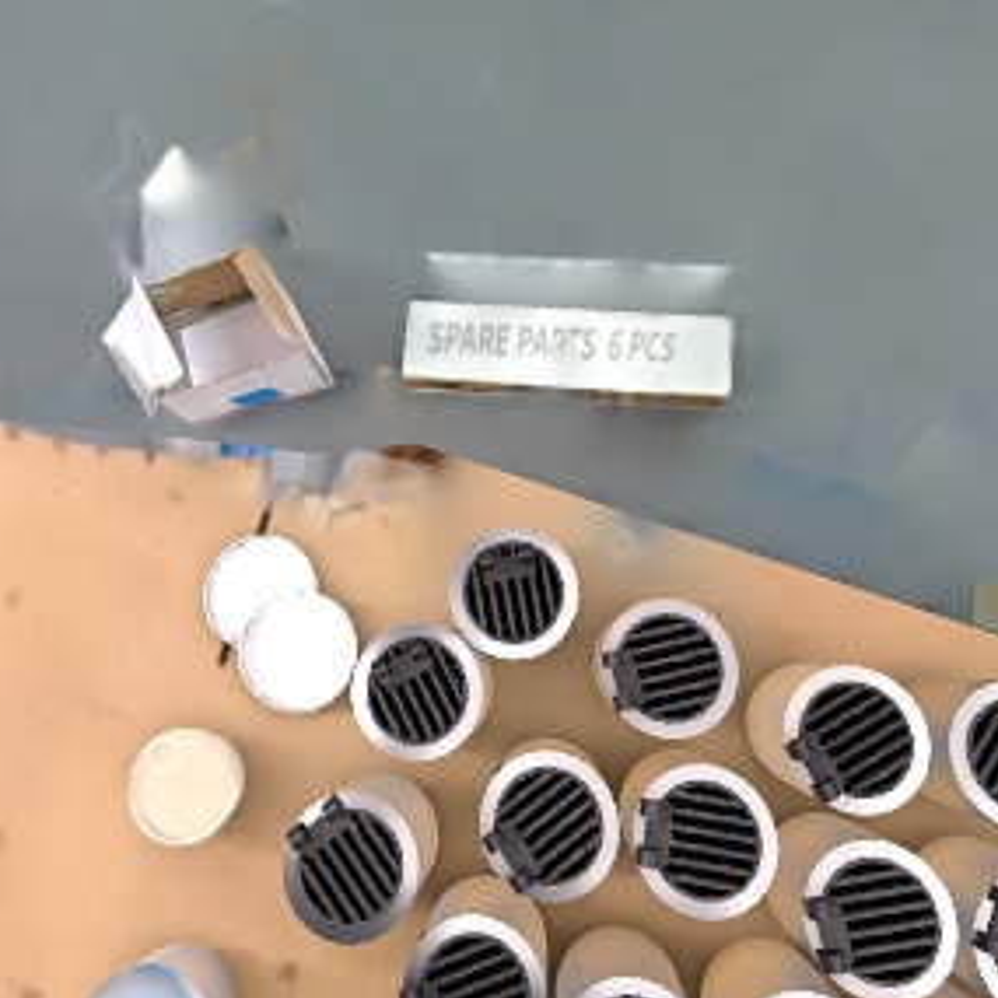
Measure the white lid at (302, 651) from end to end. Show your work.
Real span ≈ 8.8 cm
Endpoints: (238, 651), (357, 651)
Span in the image = 357 − 238 = 119 px
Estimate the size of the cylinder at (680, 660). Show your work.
Real span ≈ 8.7 cm
Endpoints: (611, 707), (724, 631)
Span in the image = √((724 − 611)² + (707 − 631)²) = 136 px
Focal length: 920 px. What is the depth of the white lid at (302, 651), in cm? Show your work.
Depth = focal length × real span ÷ span in the image = 920 × 8.8 ÷ 119 = 68.0 cm
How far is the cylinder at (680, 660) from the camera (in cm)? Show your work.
Depth = focal length × real span ÷ span in the image = 920 × 8.7 ÷ 136 = 58.9 cm
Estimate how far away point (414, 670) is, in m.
0.582
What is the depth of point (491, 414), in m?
0.813
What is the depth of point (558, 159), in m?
0.875
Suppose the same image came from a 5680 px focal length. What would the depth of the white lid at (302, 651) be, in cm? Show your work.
Depth = focal length × real span ÷ span in the image = 5680 × 8.8 ÷ 119 = 420.0 cm
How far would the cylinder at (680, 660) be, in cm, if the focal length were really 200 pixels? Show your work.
Depth = focal length × real span ÷ span in the image = 200 × 8.7 ÷ 136 = 12.8 cm
